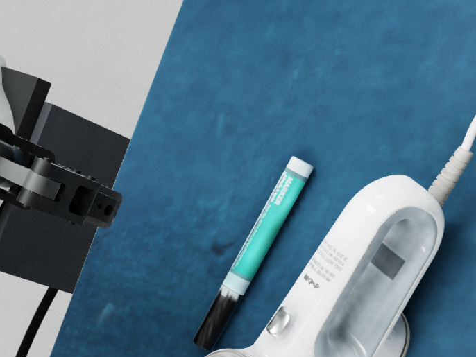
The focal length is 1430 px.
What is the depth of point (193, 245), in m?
1.005
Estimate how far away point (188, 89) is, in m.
1.043
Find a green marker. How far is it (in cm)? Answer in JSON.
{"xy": [291, 173], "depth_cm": 94.4}
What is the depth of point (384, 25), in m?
0.942
